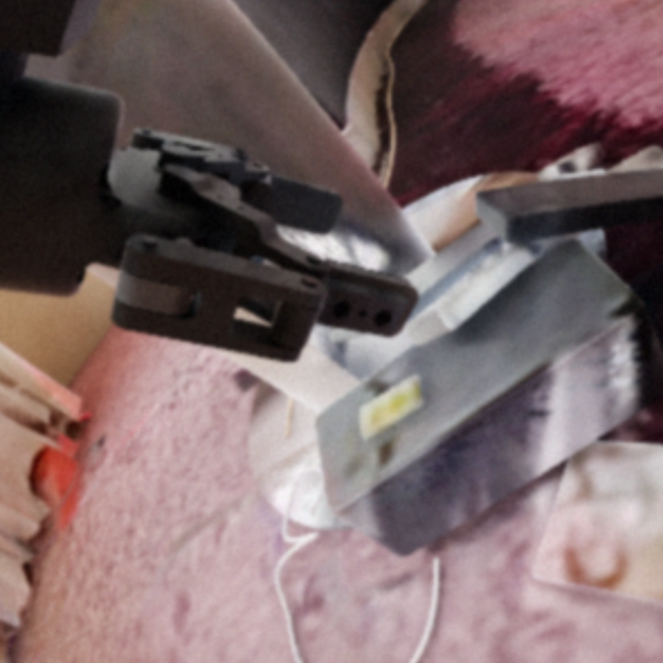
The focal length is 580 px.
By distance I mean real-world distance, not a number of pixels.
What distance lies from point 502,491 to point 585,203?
6.85 inches

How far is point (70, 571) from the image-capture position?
78.1cm

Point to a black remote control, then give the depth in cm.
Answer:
(643, 205), 31.0 cm

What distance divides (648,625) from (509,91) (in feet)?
2.240

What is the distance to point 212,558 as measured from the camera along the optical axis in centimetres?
51.3

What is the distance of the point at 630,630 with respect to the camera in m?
0.219

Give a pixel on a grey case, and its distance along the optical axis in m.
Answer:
[414,488], 0.294 m

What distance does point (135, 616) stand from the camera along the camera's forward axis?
21.97 inches

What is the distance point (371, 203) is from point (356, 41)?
1062 mm

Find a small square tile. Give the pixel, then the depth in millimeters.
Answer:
(657, 493), 246 millimeters

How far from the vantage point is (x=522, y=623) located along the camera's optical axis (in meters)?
0.263

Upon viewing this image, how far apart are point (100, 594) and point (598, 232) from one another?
0.698m

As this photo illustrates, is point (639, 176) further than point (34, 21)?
Yes

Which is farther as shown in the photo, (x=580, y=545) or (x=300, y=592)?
(x=300, y=592)

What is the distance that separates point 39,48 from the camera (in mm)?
129

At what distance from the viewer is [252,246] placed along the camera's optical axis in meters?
0.185

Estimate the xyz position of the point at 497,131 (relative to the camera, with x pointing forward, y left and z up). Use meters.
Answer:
(0.648, -0.187, 0.244)

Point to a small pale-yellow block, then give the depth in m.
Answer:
[387,407], 0.316 m

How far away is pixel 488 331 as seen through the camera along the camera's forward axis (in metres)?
0.307

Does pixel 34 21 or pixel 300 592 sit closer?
pixel 34 21

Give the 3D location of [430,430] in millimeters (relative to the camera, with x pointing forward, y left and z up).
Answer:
(288, -50, -50)
